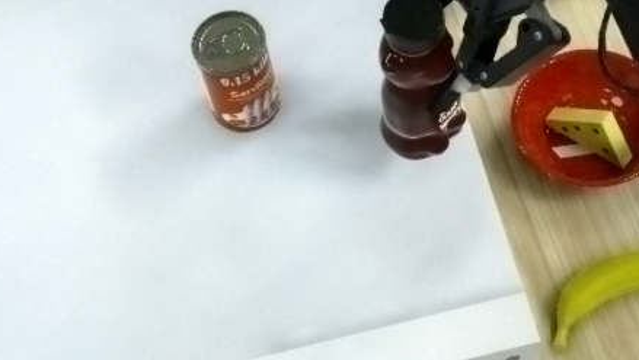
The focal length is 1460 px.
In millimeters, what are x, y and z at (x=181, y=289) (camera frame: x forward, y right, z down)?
(1039, -98, 77)

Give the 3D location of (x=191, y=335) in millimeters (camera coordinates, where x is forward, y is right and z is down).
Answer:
(1022, -89, 109)

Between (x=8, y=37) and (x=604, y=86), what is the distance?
26.10 inches

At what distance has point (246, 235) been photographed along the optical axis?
1.053 meters

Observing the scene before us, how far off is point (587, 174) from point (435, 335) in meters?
0.548

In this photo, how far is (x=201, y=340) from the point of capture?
1020 millimetres

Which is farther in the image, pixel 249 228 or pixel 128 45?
pixel 128 45

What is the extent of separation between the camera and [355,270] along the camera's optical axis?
3.385 feet

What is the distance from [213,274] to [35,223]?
0.468 feet

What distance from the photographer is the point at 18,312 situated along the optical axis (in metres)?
1.045

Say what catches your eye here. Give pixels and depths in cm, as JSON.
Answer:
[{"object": "red can", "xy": [232, 54], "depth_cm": 102.7}, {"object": "dark red bottle", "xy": [401, 91], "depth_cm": 95.4}]

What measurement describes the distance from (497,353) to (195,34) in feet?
1.004

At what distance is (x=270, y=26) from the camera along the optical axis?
1.134m

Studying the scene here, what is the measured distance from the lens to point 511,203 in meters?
1.499

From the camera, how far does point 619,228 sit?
1474 millimetres

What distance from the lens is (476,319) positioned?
1.005m
